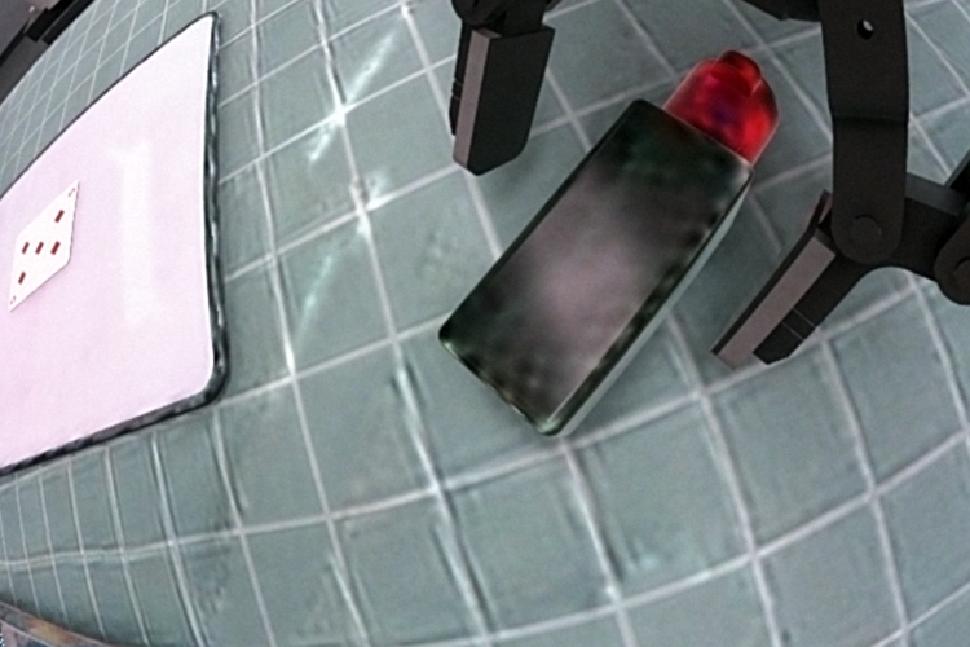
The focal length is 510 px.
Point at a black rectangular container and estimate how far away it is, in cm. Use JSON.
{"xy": [536, 320], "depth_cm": 10.5}
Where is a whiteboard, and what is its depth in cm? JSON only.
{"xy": [140, 197], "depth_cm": 20.7}
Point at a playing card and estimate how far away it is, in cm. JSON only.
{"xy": [47, 243], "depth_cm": 22.8}
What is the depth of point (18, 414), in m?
0.202
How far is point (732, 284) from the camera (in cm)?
12.8
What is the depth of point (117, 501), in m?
0.169
